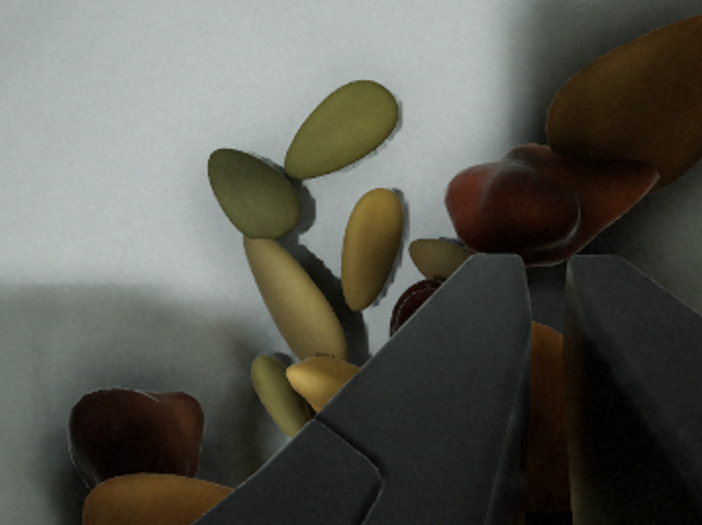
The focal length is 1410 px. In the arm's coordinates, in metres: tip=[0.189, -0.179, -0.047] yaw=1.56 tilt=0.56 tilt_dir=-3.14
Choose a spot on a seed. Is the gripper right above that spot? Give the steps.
Seed: at (293, 306)
Going straight down, the gripper lands at: (535, 322)
Gap right in the image ≈ -0.021 m
Gap up in the image ≈ 0.001 m
Image right, in the arm's axes = (cos(yaw), sin(yaw)) = (cos(1.56), sin(1.56)) = (0.011, 1.000)
Image up, in the arm's axes = (-sin(yaw), cos(yaw)) = (-1.000, 0.011)
Move = gap right * image right + gap up * image up = -0.021 * (0.011, 1.000) + 0.001 * (-1.000, 0.011) = (-0.001, -0.021) m
Goal = tip + move = (0.189, -0.179) + (-0.001, -0.021) = (0.188, -0.200) m
Distance to move = sqrt((-0.001)^2 + (-0.021)^2) = 0.021 m
Lined up (within 0.02 m)? 0.021 >= 0.02, so no
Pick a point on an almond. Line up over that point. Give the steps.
Almond: at (667, 93)
Going straight down, the gripper lands at: (535, 322)
Gap right in the image ≈ 0.012 m
Gap up in the image ≈ 0.020 m
Image right, in the arm's axes = (cos(yaw), sin(yaw)) = (cos(1.56), sin(1.56)) = (0.011, 1.000)
Image up, in the arm's axes = (-sin(yaw), cos(yaw)) = (-1.000, 0.011)
Move = gap right * image right + gap up * image up = 0.012 * (0.011, 1.000) + 0.020 * (-1.000, 0.011) = (-0.020, 0.012) m
Goal = tip + move = (0.189, -0.179) + (-0.020, 0.012) = (0.169, -0.167) m
Distance to move = sqrt((-0.020)^2 + 0.012^2) = 0.023 m
Already lined up (within 0.02 m)? 0.023 >= 0.02, so no
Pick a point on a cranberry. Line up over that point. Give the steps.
Cranberry: at (502, 216)
Going straight down, the gripper lands at: (535, 322)
Gap right in the image ≈ -0.003 m
Gap up in the image ≈ 0.009 m
Image right, in the arm's axes = (cos(yaw), sin(yaw)) = (cos(1.56), sin(1.56)) = (0.011, 1.000)
Image up, in the arm's axes = (-sin(yaw), cos(yaw)) = (-1.000, 0.011)
Move = gap right * image right + gap up * image up = -0.003 * (0.011, 1.000) + 0.009 * (-1.000, 0.011) = (-0.009, -0.003) m
Goal = tip + move = (0.189, -0.179) + (-0.009, -0.003) = (0.180, -0.182) m
Distance to move = sqrt((-0.009)^2 + (-0.003)^2) = 0.009 m
Already lined up (within 0.02 m)? 0.009 < 0.02, so yes
